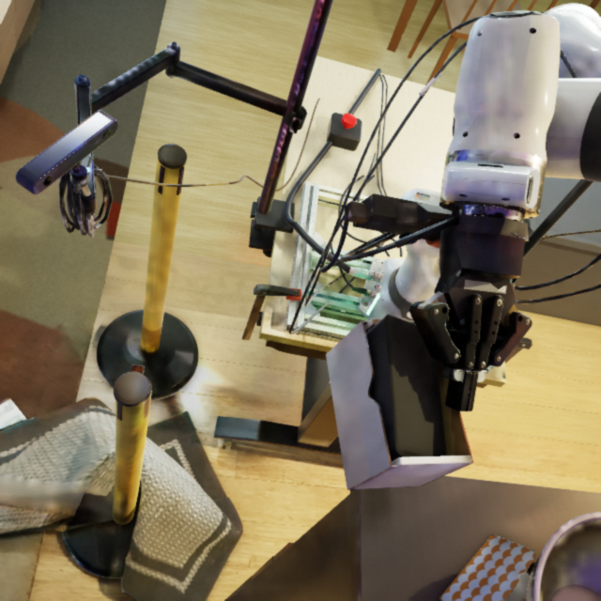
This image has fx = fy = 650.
Query: Is it the open box located at (351,417) or the barrier post located at (161,347) that's farther from the camera? Return JSON.
Result: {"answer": "barrier post"}
Query: Is it the door mat located at (177,472) or the spot at (192,376) that's farther from the camera? Return JSON.
Result: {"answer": "spot at (192,376)"}
Query: Is it the spot at (380,464) or the spot at (581,30) that's farther from the camera? Return JSON.
Result: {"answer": "spot at (581,30)"}
Query: Is it the spot at (389,431) or the spot at (221,582) that's farther from the camera? Return JSON.
Result: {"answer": "spot at (221,582)"}
